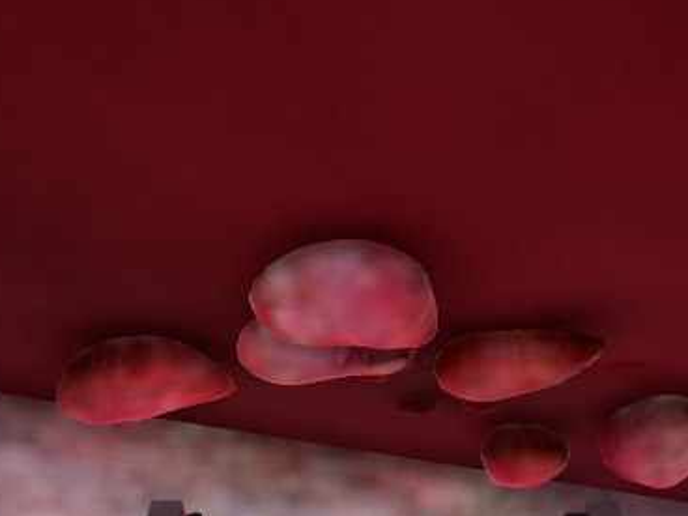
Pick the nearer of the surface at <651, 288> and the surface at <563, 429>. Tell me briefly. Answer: the surface at <651, 288>
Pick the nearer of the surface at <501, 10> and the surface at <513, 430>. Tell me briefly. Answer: the surface at <501, 10>
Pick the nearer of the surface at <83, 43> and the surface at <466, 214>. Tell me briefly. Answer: the surface at <83, 43>
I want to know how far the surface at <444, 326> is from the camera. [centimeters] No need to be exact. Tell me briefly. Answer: Close to 18 cm.
